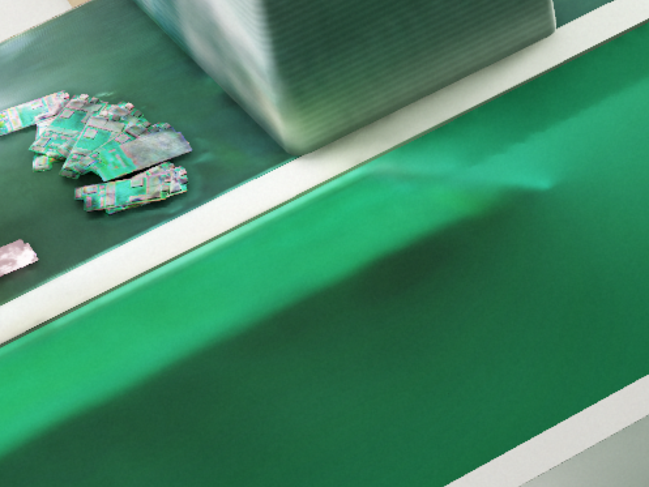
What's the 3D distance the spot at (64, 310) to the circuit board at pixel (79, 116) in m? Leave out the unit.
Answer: 0.28
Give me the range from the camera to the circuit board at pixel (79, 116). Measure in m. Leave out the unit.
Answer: 2.74
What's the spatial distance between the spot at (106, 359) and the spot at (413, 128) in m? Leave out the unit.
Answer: 0.39
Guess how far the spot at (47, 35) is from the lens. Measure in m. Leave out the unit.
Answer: 2.87
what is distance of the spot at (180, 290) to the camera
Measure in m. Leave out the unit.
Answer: 2.53
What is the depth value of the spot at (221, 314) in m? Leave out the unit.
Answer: 2.49
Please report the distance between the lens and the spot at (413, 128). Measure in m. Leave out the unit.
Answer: 2.64
